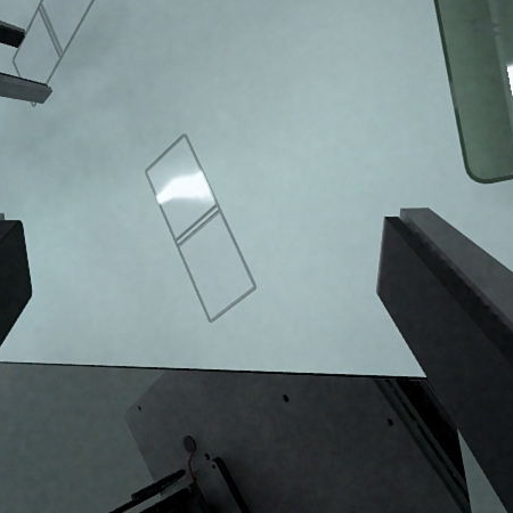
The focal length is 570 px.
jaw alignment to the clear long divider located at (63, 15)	left: 4 inches, up: 1 inch
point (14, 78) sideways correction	left: 5 inches
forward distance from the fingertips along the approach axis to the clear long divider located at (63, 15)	13 inches
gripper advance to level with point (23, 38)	14 inches
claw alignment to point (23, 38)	left: 5 inches, up: 1 inch
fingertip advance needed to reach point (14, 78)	12 inches
